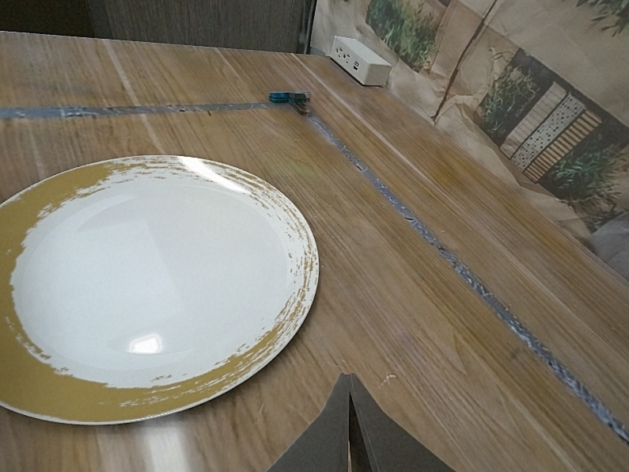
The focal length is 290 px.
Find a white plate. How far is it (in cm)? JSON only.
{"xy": [207, 270], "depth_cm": 25.8}
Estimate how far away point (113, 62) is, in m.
0.431
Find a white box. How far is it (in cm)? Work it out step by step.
Location: (373, 74)
Edges: (333, 42), (386, 82)
Apparent size = sqrt((386 - 333)**2 + (82 - 42)**2) = 66 px
Physical size ~ 15.5 cm
Depth = focal length * physical size / apparent size = 290 * 15.5 / 66 = 68.1 cm
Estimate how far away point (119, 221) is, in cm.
26.5
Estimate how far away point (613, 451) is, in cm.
25.9
